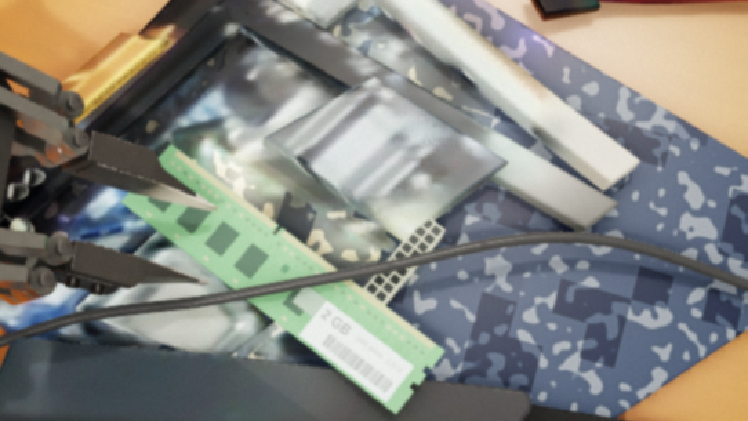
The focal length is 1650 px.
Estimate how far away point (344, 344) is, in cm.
61.5
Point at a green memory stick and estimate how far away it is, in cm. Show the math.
Location: (351, 345)
Opposite edges: (322, 357), (370, 294)
Size in pixels = √((370 - 322)² + (357 - 294)²) = 79 px
Real size ≈ 3.0 cm
Distance = focal length × real size / size in pixels = 1650 × 3.0 / 79 = 62.7 cm
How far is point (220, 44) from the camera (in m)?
0.658
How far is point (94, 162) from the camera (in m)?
0.587
